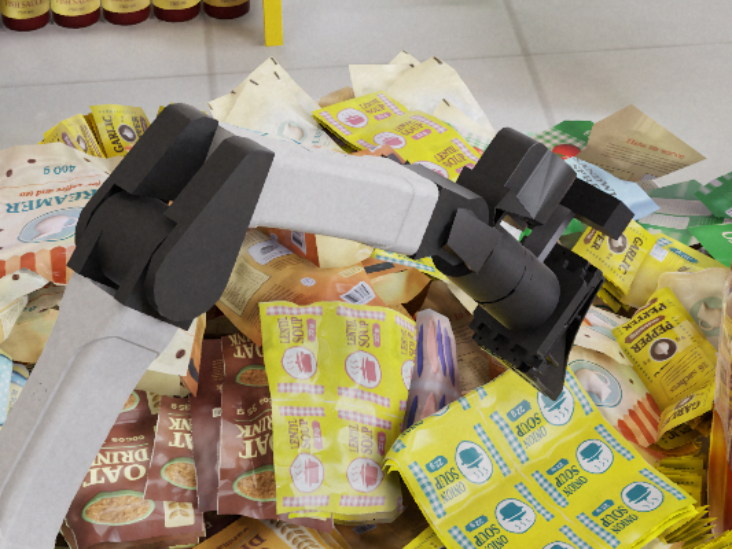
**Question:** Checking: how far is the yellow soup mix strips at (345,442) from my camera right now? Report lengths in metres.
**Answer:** The depth is 1.85 m.

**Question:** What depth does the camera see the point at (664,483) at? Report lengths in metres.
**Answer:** About 1.83 m from the camera.

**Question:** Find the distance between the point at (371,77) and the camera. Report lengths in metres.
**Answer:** Somewhere near 2.26 m.

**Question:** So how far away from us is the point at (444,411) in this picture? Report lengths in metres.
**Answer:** Roughly 1.86 m from the viewpoint.

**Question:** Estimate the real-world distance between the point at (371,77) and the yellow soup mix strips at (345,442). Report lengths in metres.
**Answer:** 0.53 m

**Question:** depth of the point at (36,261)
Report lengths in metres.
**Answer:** 1.84 m from the camera.

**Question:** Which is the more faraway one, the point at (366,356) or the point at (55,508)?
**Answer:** the point at (366,356)

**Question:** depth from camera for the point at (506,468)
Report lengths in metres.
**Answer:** Depth: 1.86 m.

